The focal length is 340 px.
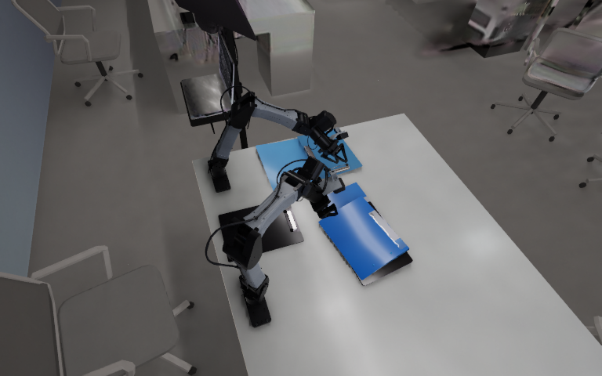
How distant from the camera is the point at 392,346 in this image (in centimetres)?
115.4

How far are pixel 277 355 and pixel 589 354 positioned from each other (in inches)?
41.99

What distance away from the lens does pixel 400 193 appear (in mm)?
1566

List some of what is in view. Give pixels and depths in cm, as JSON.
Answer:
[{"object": "black rectangular slab", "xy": [396, 262], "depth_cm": 132.0}, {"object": "blue folder", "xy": [363, 243], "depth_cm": 135.5}, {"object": "chair", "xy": [115, 319], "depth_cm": 146.0}]

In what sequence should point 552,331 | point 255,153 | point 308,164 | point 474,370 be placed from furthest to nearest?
point 255,153 → point 552,331 → point 474,370 → point 308,164

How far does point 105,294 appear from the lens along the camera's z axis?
152.7 centimetres

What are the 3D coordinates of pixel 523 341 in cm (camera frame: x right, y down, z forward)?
(77.4, 53.4, 117.9)

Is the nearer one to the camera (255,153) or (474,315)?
(474,315)

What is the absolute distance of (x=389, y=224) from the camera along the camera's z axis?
1.46 metres

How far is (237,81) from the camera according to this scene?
70.41 inches

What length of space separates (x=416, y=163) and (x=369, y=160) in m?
0.23

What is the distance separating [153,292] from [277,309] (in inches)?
26.36

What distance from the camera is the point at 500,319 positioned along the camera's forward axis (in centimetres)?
122.2

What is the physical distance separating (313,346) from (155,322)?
0.74 meters

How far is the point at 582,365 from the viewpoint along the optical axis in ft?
3.73

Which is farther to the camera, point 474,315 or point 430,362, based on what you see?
point 474,315

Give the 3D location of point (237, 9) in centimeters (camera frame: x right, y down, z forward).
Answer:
(-22.7, -64.1, 121.8)

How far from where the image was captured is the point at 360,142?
1.76 meters
